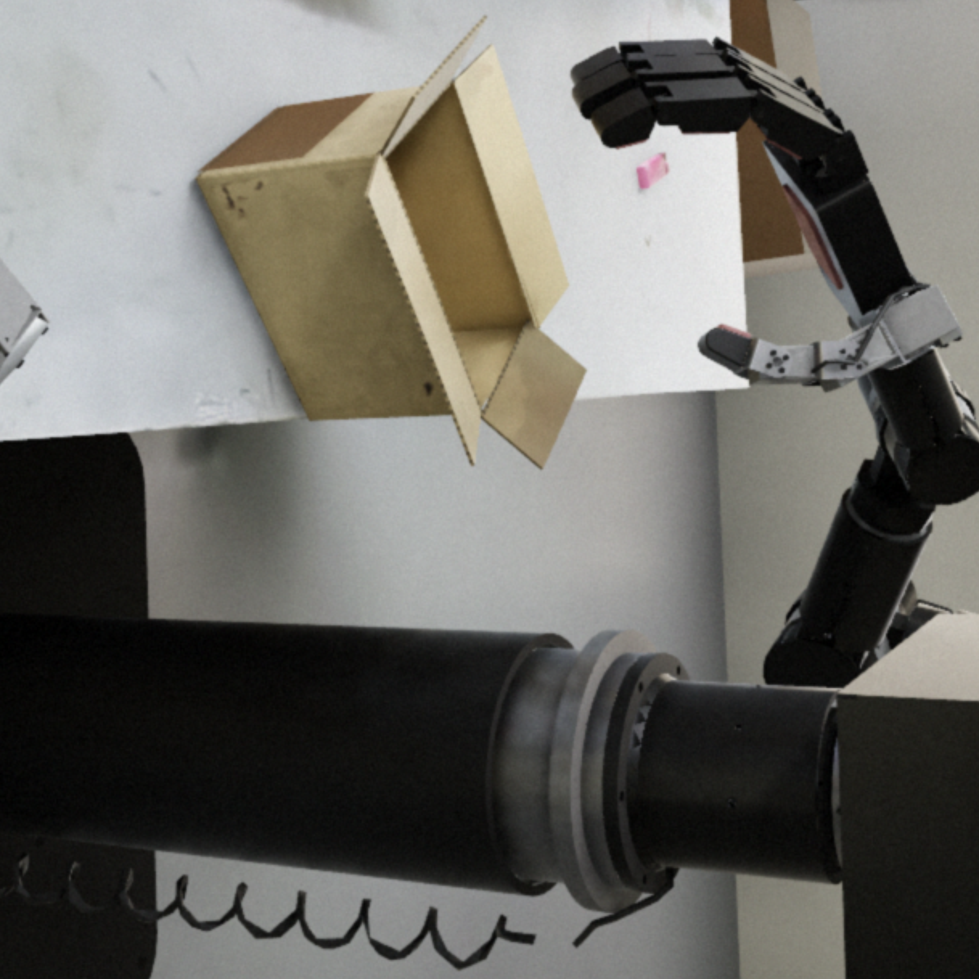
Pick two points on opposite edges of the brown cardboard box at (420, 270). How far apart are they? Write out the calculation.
Actual size ≈ 22.1 cm
Endpoints: (349, 116), (496, 432)
Size in the image = √((496 − 349)² + (432 − 116)²) = 349 px
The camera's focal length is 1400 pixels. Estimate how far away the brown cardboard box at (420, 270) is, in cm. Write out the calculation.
Depth = focal length × actual size ÷ size in the image = 1400 × 22.1 ÷ 349 = 88.7 cm
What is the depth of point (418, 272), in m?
0.831
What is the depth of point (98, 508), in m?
1.336
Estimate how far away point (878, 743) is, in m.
0.685
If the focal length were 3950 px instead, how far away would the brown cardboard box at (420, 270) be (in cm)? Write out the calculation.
Depth = focal length × actual size ÷ size in the image = 3950 × 22.1 ÷ 349 = 250.1 cm
